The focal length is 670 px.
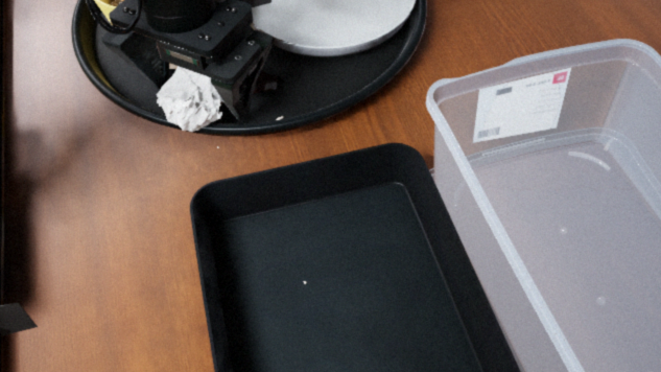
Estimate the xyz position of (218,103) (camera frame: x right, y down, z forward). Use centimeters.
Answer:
(-9.8, -7.2, 59.0)

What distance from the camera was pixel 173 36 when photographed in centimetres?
52.2

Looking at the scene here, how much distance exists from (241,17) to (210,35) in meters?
0.031

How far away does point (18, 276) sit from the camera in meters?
0.522

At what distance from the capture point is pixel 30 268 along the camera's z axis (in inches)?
20.74

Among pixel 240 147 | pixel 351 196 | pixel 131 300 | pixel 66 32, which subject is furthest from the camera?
pixel 66 32

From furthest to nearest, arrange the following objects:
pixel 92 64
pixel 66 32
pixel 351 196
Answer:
pixel 66 32
pixel 92 64
pixel 351 196

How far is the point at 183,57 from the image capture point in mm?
527

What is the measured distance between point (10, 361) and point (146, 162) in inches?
7.72

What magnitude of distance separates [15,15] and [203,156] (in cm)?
30.8

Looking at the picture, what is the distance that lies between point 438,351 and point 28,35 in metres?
0.534

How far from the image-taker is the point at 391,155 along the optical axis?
545 millimetres

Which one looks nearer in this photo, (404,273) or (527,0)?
(404,273)

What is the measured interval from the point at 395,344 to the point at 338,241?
0.096 metres

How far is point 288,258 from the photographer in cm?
52.3

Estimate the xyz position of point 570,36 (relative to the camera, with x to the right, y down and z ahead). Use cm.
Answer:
(24.5, -15.3, 68.4)

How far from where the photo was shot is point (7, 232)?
0.549m

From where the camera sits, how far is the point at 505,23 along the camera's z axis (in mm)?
698

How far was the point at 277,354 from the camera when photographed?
1.553 feet

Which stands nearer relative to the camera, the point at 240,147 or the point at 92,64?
the point at 240,147

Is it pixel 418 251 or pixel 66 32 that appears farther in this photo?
pixel 66 32

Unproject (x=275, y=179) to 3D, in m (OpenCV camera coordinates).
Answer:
(-0.044, -0.005, 0.532)

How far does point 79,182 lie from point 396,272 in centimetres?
28.4
